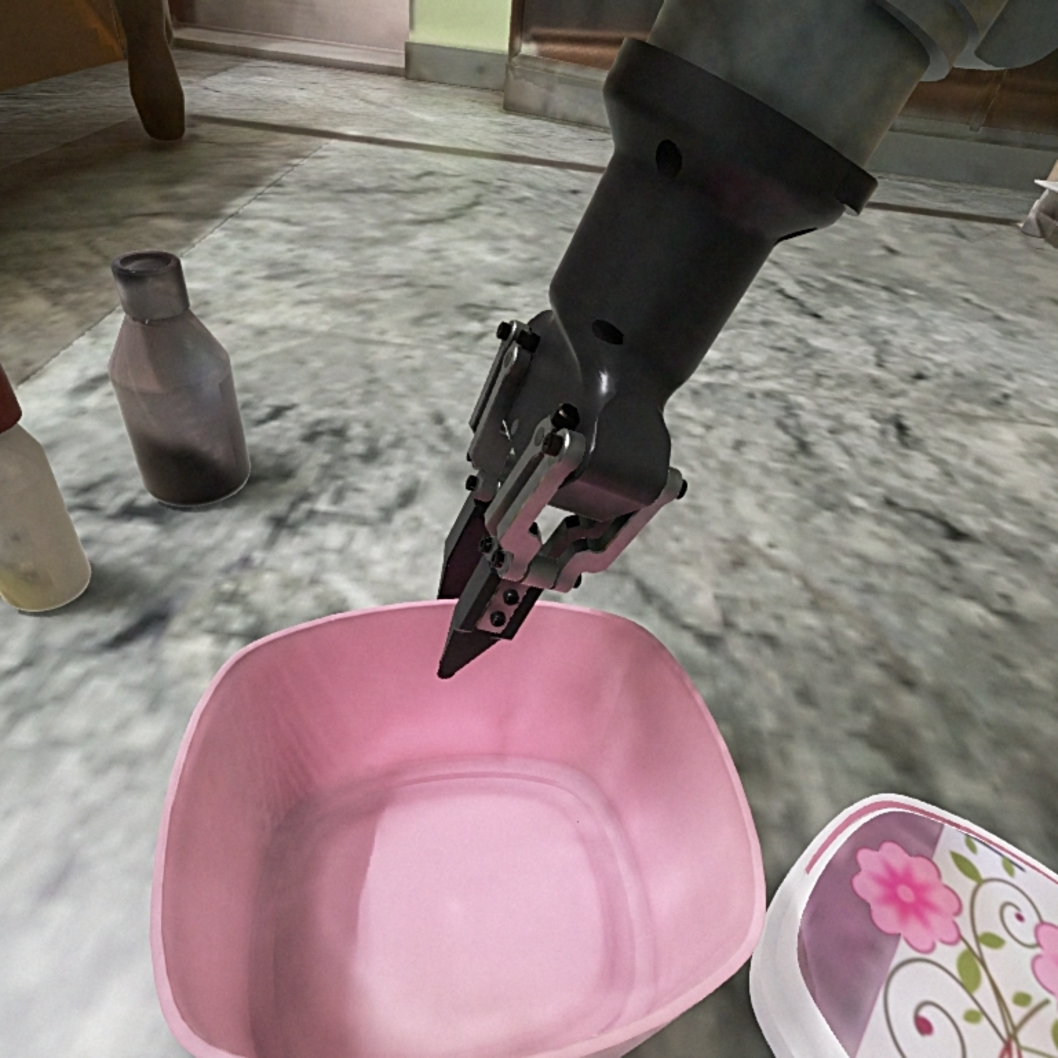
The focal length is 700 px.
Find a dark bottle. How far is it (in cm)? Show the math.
Position in the image: (199, 420)
Opposite edges: (159, 318), (196, 506)
Span in the image = √((196 - 159)² + (506 - 318)²) = 192 px
Physical span ≈ 11.5 cm
Distance = focal length × physical span / span in the image = 700 × 11.5 / 192 = 41.9 cm
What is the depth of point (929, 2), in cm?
13.7
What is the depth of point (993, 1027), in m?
0.243
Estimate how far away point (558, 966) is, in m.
0.263
